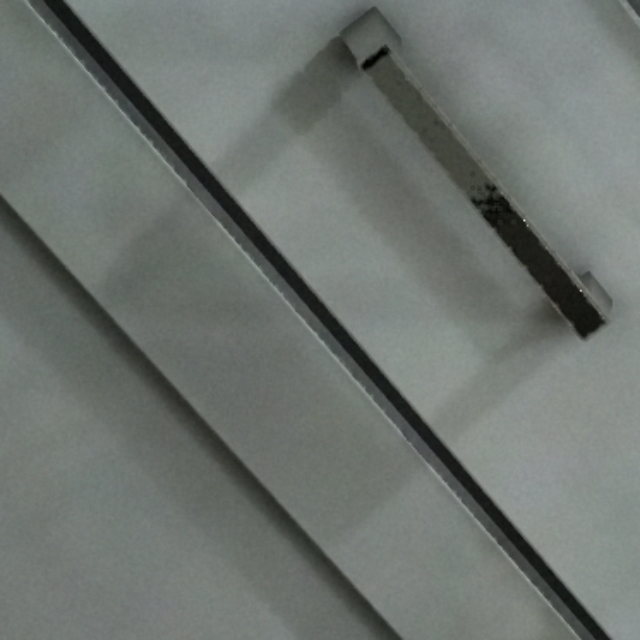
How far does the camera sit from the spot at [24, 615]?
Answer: Close to 103.6 cm.
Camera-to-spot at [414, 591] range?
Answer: Maybe 103.0 cm.
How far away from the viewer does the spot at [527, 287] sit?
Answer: 97.7 cm or so.
